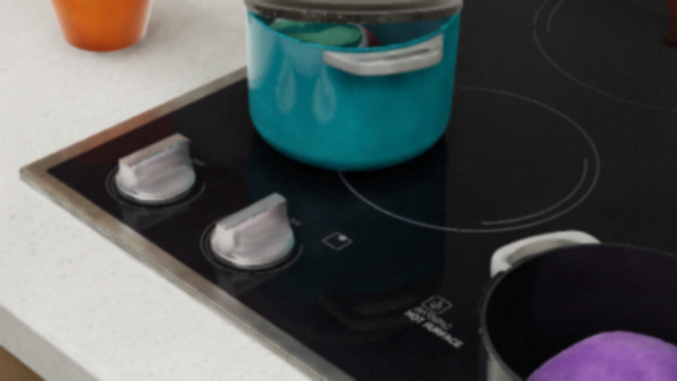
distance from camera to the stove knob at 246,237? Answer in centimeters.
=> 83.9
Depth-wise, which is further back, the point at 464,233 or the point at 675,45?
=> point at 675,45
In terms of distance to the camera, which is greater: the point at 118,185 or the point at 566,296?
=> point at 118,185
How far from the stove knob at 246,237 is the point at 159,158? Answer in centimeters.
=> 7.6
